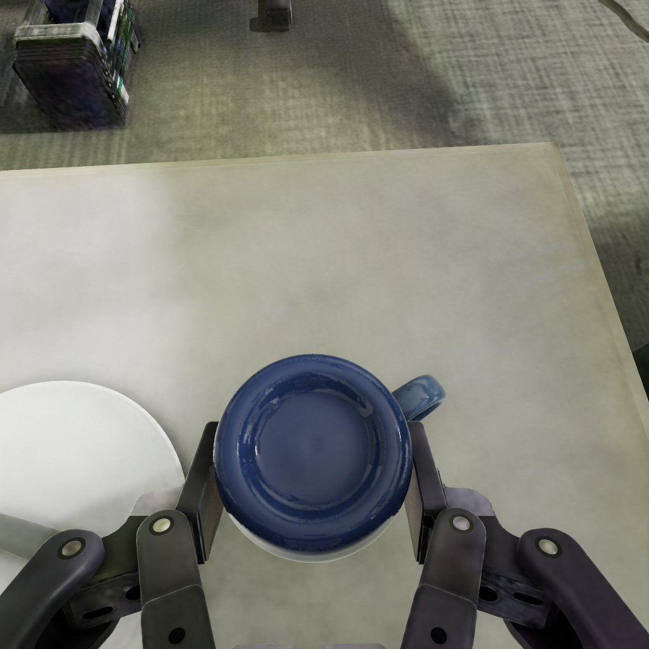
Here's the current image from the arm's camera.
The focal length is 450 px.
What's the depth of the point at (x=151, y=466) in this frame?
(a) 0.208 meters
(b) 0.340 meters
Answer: a
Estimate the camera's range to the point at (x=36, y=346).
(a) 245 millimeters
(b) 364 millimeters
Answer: a
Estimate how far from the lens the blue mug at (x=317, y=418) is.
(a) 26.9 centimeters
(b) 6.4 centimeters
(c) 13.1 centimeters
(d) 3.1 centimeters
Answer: c
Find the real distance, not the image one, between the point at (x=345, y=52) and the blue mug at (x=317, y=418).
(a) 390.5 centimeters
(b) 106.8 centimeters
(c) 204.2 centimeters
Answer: b
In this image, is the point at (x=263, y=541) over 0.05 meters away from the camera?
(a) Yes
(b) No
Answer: a
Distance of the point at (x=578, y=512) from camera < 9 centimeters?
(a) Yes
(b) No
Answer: b
